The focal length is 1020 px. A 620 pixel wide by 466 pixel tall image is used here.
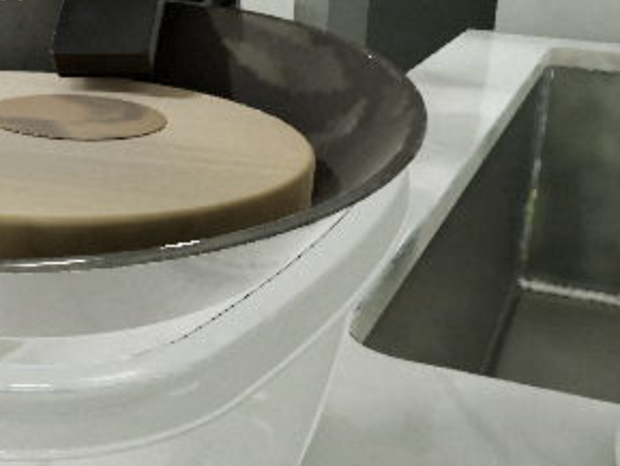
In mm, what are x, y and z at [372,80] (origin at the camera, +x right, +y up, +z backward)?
(12, 30, -205)

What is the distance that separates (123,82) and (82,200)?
0.084m

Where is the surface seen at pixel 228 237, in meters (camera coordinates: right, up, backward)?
(-0.011, -0.001, -0.136)

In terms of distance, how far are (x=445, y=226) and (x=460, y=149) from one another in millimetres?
61

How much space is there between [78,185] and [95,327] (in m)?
0.022

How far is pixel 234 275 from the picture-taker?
15.3 centimetres

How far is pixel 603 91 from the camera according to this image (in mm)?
960

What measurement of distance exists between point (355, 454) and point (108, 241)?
0.131m

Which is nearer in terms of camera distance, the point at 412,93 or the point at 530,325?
the point at 412,93

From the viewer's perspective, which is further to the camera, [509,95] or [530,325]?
[530,325]

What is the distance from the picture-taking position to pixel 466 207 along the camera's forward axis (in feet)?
1.934

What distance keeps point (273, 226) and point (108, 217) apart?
0.023 metres

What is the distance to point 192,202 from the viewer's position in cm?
15.1

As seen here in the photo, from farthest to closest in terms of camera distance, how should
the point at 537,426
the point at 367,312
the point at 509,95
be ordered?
the point at 509,95 > the point at 367,312 > the point at 537,426

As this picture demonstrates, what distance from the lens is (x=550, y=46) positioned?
960 mm

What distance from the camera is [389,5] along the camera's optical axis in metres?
1.106

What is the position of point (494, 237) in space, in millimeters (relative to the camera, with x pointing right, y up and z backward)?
(136, -3, -769)

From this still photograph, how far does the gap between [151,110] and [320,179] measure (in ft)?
0.119

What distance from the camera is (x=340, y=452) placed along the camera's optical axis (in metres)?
0.256

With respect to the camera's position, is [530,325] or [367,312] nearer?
[367,312]

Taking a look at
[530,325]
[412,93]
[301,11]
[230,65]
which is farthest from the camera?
[301,11]

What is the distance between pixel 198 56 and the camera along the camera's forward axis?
0.236 metres

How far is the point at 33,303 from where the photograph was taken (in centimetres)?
13.9
